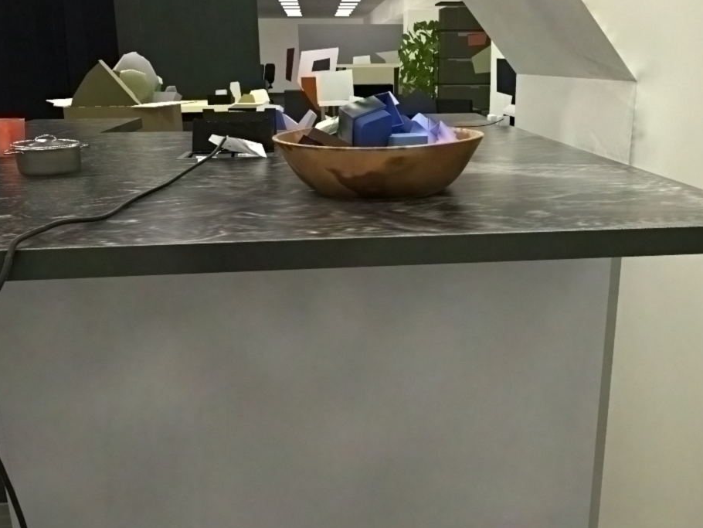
Input: Is point (x=423, y=139) less than 200 centimetres away from where the picture was taken? Yes or no?
Output: yes
Input: Is point (x=292, y=181) less than 300 centimetres away from where the picture was taken? Yes or no?
Output: yes
Input: Is point (x=142, y=183) less than 84 centimetres away from where the picture was taken? Yes or no?
Output: no
Input: Is the white tag located at (x=256, y=148) less than 300 centimetres away from where the picture was taken? Yes or no?
Output: yes
Input: Is the small silver metal pot located at (x=32, y=167) less than 200 centimetres away from where the picture was taken? Yes or no?
Output: yes
Input: Is the brown wooden bowl located at (x=354, y=182) less than 80 centimetres away from where the picture was taken? Yes or no?
Output: no
Input: Need the camera-distance difference: point (x=292, y=193) minus point (x=372, y=253).
Output: 26.5 centimetres
